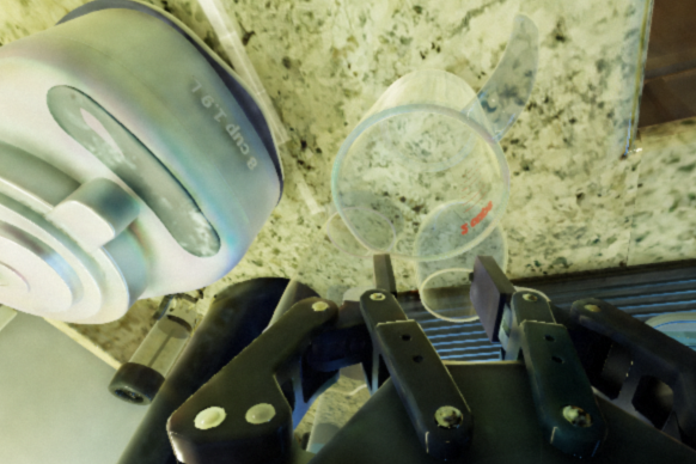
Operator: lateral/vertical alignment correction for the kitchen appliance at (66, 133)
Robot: 216 millimetres left, then 49 millimetres up
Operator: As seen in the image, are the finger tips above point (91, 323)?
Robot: yes
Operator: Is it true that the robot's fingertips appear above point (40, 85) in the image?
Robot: no
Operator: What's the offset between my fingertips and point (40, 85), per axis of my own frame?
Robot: 215 millimetres left, then 76 millimetres up, then 107 millimetres forward
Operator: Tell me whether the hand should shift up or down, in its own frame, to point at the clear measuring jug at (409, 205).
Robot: down
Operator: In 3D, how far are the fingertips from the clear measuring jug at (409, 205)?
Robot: 166 millimetres
